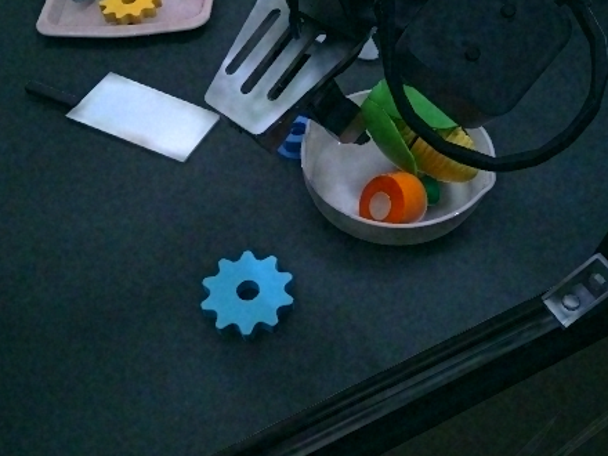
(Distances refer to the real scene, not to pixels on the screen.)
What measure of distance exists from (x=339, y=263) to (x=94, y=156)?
19.4 cm

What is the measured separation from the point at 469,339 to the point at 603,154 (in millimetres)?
180

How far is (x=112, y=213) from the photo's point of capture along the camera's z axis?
1.229 ft

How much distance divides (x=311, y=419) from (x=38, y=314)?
0.18 m

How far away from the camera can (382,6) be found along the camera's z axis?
0.21 metres

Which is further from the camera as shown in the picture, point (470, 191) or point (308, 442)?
point (470, 191)

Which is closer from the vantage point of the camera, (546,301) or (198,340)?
(546,301)

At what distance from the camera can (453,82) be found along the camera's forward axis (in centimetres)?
20.1

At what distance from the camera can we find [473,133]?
36.9 cm

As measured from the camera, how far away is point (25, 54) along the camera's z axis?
1.565 feet

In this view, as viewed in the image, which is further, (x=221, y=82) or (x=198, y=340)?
(x=198, y=340)

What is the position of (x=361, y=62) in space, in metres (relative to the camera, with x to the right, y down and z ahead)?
(0.045, -0.129, 0.450)

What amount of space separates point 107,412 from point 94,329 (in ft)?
0.17

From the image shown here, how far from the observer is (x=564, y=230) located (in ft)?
1.16

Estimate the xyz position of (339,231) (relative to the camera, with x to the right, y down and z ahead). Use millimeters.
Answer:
(22, 2, 359)

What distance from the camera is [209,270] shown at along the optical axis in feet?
1.14

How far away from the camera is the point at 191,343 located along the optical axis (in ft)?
1.05

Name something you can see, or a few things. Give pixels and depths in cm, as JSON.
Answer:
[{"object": "white cleaver", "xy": [169, 123], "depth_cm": 41.6}, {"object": "toy corn cob", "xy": [391, 148], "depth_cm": 34.2}, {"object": "blue gear", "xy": [281, 301], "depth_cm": 32.0}]
